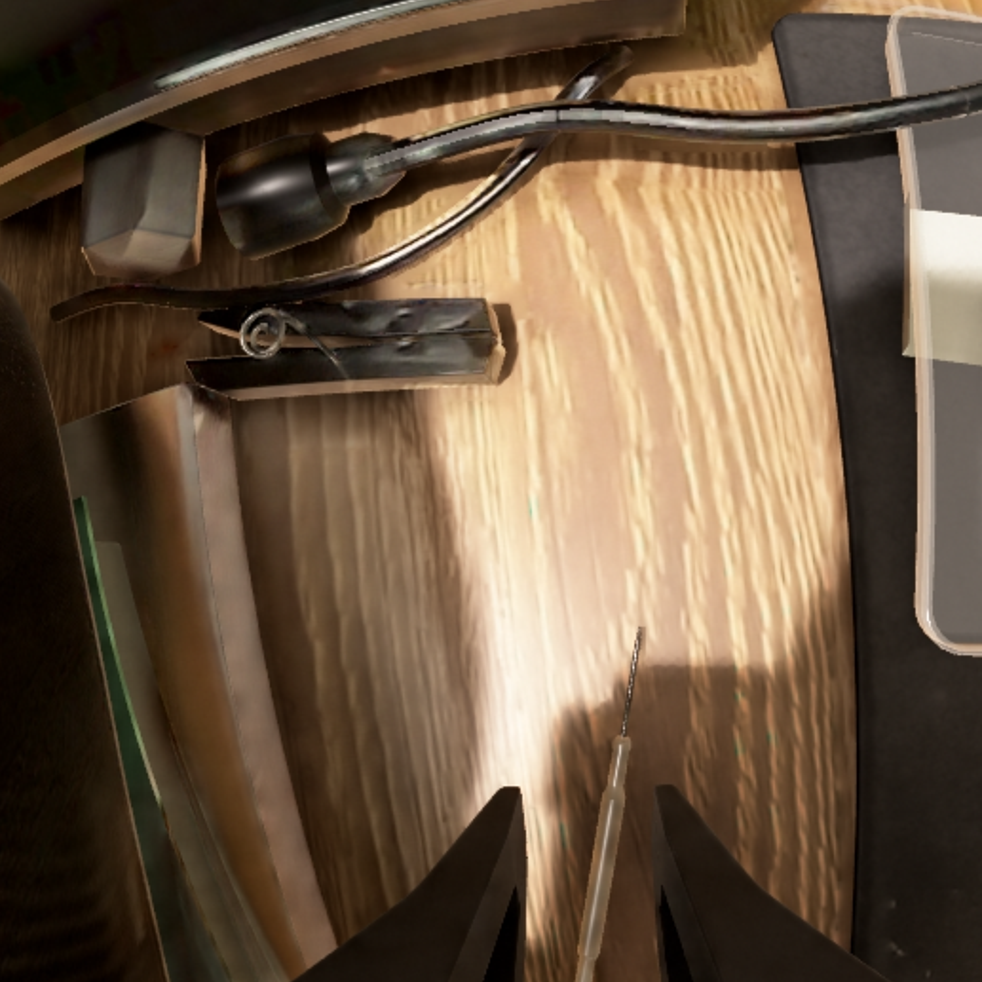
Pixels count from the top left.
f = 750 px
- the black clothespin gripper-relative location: left 0.03 m, up 0.06 m, forward 0.04 m
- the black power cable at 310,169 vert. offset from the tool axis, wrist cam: up 0.09 m
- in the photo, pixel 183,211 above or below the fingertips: above
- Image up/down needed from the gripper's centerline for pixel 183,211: up
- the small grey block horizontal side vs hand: left
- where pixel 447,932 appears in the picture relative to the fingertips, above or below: below
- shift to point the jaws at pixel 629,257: right 0.01 m, up 0.08 m
